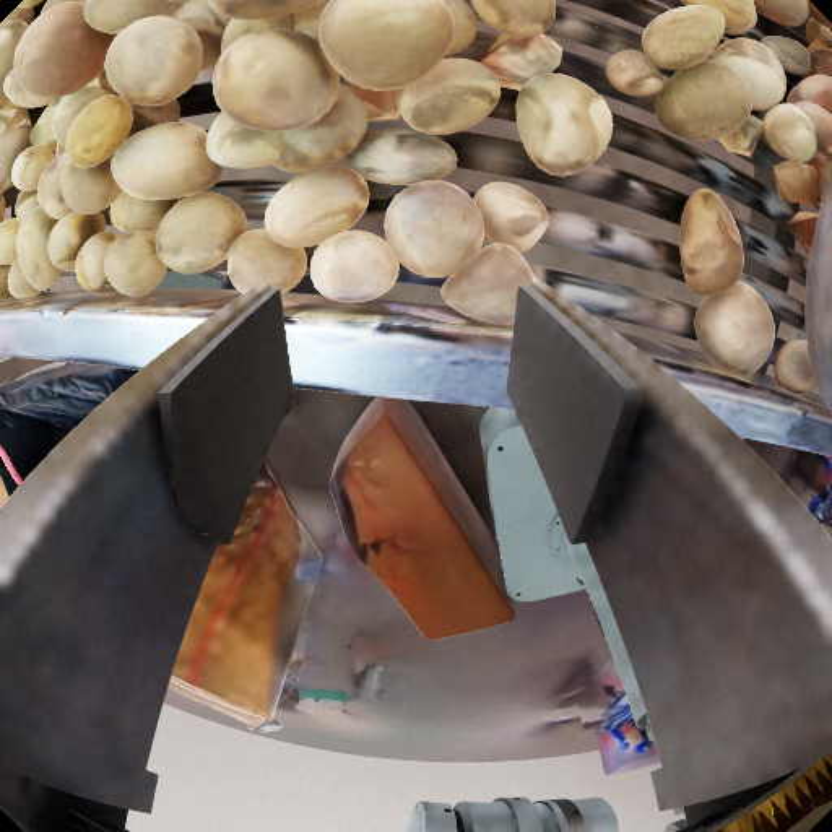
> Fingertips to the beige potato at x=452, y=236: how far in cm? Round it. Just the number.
7
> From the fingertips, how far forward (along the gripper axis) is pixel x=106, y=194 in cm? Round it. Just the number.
8
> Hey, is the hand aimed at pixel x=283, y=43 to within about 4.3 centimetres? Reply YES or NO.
NO.
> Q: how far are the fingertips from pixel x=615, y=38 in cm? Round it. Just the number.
21
